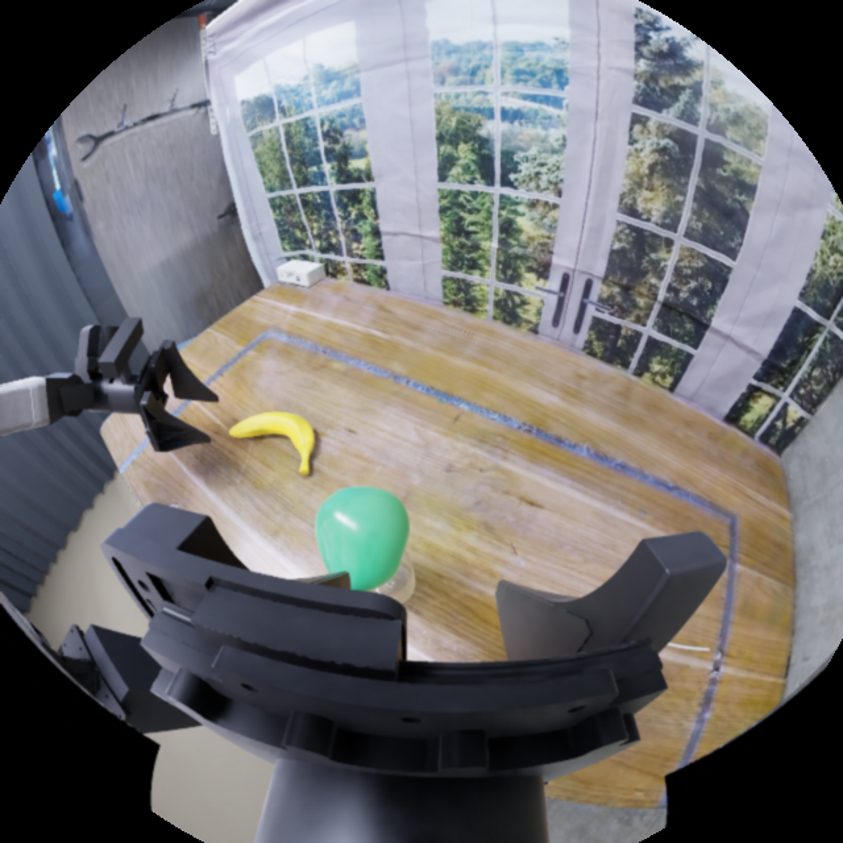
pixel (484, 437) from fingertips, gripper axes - 3 in to the right, 3 in down and 14 in forward
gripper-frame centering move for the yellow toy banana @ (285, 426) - 9 in to the left and 2 in down
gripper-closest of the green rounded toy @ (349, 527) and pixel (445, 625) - the green rounded toy @ (349, 527)
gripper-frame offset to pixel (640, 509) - 13 in to the right, 6 in down and 9 in forward
